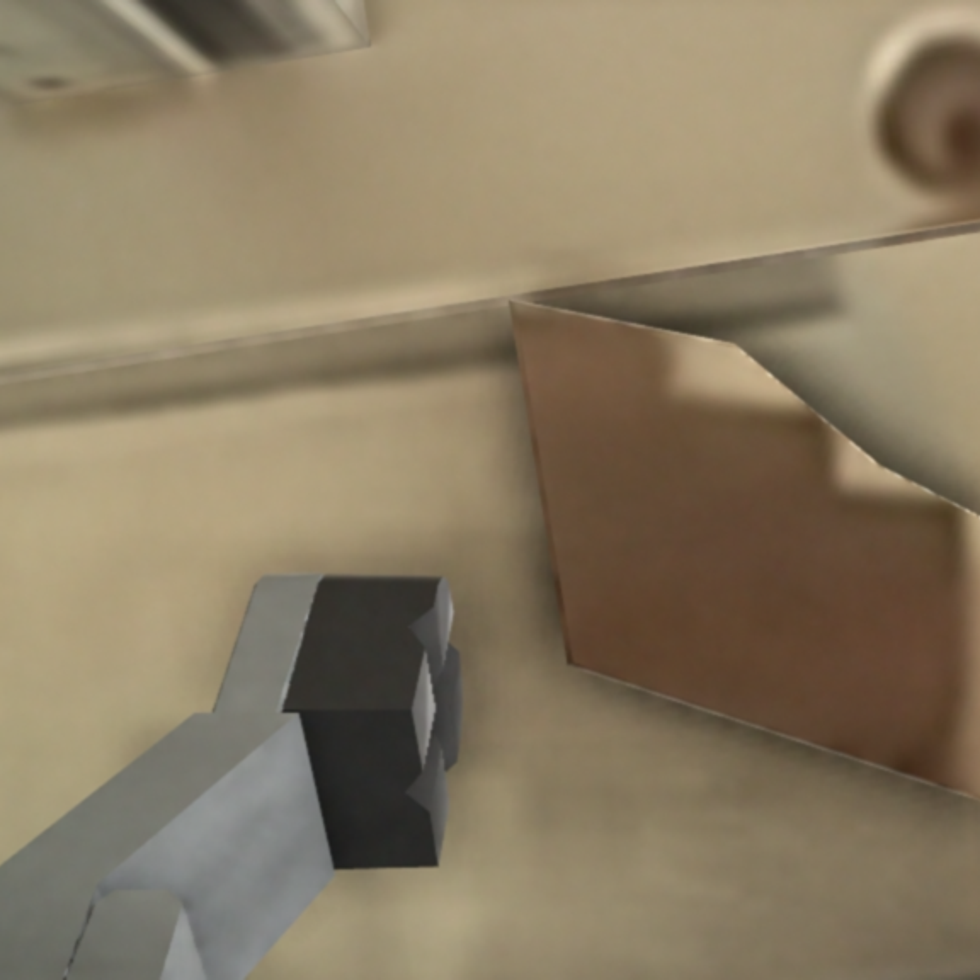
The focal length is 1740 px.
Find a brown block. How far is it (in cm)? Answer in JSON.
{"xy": [691, 594], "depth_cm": 14.7}
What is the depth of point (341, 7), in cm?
14.4
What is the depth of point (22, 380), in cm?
16.2
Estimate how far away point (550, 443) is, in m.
0.147
